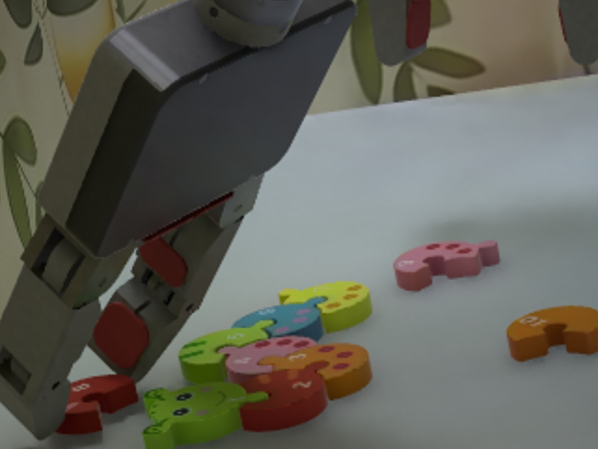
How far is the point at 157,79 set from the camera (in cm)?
89.4

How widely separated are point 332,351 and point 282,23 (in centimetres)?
24.3

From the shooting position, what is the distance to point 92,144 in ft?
3.038

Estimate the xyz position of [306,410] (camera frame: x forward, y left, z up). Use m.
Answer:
(1.054, -0.004, -0.094)

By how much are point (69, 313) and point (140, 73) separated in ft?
0.486

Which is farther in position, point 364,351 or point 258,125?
point 364,351

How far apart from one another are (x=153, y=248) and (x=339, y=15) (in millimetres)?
181

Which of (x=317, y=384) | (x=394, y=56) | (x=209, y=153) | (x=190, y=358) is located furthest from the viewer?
(x=394, y=56)

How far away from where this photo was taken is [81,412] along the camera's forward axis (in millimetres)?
1082

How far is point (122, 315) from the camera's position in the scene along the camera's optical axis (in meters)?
1.113

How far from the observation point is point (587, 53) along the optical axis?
1.222 meters

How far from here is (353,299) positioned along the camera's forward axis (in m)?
1.181

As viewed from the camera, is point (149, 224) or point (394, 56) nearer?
point (149, 224)

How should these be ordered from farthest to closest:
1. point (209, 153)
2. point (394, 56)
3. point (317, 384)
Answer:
1. point (394, 56)
2. point (317, 384)
3. point (209, 153)

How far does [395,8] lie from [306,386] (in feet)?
0.985

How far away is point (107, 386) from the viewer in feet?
3.645

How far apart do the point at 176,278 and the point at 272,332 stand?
0.091m

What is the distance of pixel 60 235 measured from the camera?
3.251 ft

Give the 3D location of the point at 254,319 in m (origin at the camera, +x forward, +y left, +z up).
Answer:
(1.180, 0.025, -0.054)

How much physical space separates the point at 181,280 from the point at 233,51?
0.194 m

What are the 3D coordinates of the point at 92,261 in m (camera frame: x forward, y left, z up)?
(0.971, 0.096, -0.017)

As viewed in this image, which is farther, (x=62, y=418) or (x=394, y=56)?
(x=394, y=56)

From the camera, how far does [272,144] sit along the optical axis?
1.029m
